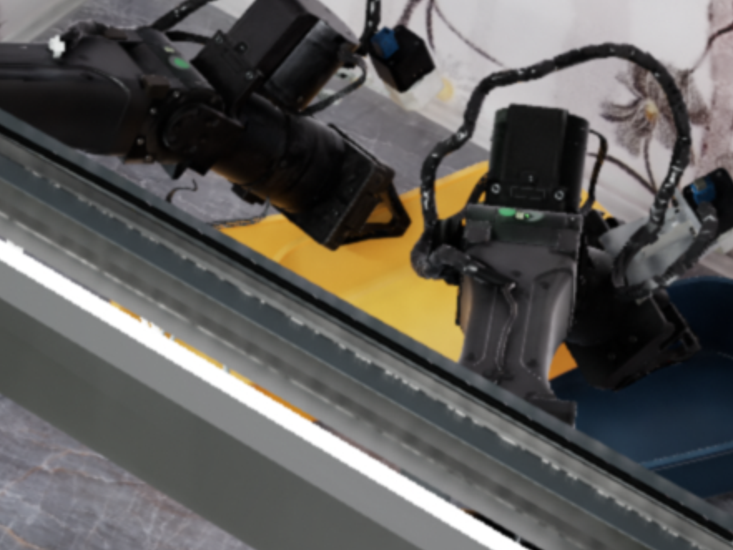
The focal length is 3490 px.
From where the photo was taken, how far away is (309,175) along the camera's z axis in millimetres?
2295

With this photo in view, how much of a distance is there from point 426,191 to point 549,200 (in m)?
0.075

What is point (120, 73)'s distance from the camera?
215.7 cm

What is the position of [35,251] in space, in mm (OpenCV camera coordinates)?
(-120, -8, 1265)

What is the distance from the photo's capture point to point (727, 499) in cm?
243.3

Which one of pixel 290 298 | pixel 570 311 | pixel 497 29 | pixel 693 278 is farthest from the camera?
pixel 497 29

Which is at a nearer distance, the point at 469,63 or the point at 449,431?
the point at 449,431

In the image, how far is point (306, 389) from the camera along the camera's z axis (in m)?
1.207

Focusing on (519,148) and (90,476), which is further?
(90,476)

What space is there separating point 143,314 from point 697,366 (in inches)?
52.02

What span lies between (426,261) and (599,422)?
1.486ft

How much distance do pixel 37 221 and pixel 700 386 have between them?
1.297 metres

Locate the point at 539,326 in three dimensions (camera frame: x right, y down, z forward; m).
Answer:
(0.096, 0.029, 1.947)

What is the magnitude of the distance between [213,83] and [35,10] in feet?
2.113

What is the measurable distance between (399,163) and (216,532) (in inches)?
16.05

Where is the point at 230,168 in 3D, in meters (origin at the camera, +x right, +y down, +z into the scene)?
(-0.088, -0.069, 2.262)

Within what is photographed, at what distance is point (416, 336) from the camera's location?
7.833 feet

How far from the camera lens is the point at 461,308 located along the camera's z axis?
6.666 ft

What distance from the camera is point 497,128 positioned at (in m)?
2.147

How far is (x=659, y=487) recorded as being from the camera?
115.0 centimetres

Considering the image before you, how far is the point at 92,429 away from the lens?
1.260 m

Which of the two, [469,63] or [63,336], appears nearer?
[63,336]

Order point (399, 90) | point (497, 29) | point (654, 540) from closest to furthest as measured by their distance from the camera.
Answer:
point (654, 540) → point (399, 90) → point (497, 29)
